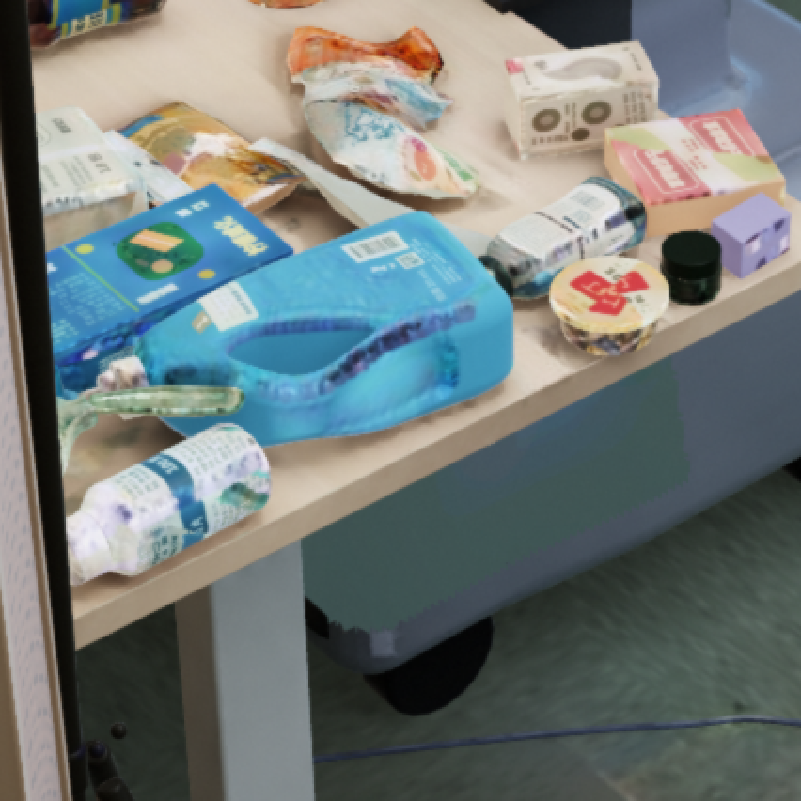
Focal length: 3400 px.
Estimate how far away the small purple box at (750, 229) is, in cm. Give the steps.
True size ≈ 4.1 cm
Edge pixels: (737, 207), (769, 261)
Size in the image = √((769 − 737)² + (261 − 207)²) = 63 px
Distance from the camera = focal length × true size / size in the image = 3400 × 4.1 / 63 = 221.3 cm
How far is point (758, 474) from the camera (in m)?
3.00
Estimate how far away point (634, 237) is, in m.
2.23
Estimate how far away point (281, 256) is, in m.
2.15
